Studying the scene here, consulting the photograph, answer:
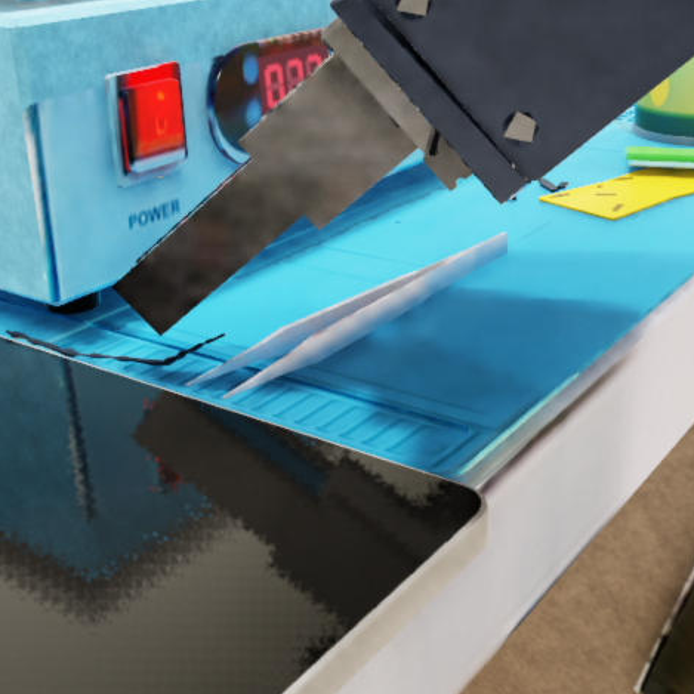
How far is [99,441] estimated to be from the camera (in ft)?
0.80

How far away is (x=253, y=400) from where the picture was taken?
0.27 meters

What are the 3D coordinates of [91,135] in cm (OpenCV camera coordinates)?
(-6.7, -5.6, 29.4)

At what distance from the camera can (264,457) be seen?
23.3cm

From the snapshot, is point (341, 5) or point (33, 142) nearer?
point (341, 5)

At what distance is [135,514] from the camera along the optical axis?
0.706ft

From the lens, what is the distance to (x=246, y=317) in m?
0.32

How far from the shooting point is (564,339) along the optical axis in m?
0.30

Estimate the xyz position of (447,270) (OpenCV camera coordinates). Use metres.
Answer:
(0.031, -0.023, 0.335)

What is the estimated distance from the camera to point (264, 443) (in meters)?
0.24

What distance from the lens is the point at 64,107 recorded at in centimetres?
28.5

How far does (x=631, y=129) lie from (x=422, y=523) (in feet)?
1.19

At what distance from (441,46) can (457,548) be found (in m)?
0.09

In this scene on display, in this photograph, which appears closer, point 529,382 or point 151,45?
point 529,382

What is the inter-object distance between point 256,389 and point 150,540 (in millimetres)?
77

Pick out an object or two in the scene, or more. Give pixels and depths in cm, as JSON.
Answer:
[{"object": "green scraper", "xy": [632, 154], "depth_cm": 45.0}, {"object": "yellow card", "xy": [634, 190], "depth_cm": 42.1}, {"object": "silver tweezers", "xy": [304, 351], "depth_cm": 28.3}]

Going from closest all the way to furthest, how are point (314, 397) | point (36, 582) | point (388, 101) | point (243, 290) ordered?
point (36, 582) → point (388, 101) → point (314, 397) → point (243, 290)

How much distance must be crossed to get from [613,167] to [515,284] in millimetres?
146
